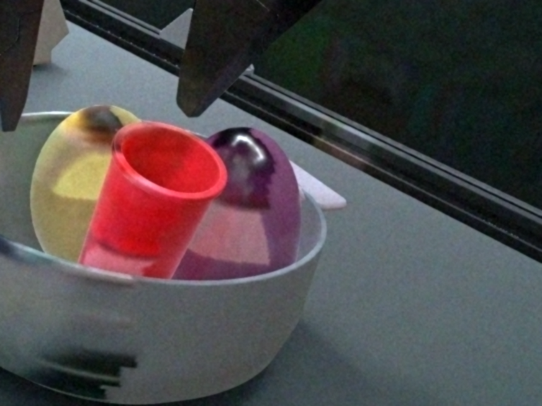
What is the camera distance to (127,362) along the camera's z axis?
0.676 ft

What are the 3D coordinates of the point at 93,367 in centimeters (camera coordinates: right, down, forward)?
(-4.5, 4.2, 20.6)

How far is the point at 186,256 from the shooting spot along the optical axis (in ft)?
0.780

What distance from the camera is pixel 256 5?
0.808ft

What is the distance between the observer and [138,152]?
8.13 inches

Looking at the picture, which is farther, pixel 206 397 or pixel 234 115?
pixel 234 115

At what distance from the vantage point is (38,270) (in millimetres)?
197

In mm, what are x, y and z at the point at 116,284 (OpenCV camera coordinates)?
(-37, 20, 196)

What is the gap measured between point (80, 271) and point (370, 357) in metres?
0.132

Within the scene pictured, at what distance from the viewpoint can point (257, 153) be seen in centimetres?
23.4

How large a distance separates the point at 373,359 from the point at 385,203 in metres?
0.157

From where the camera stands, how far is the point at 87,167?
25.3cm

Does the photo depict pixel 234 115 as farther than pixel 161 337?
Yes

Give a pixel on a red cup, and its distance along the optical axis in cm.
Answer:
[153, 204], 18.7 cm

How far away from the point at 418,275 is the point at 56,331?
0.655 feet

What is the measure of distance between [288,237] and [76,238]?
71 millimetres

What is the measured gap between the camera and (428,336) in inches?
12.36

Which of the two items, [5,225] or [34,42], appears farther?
[5,225]
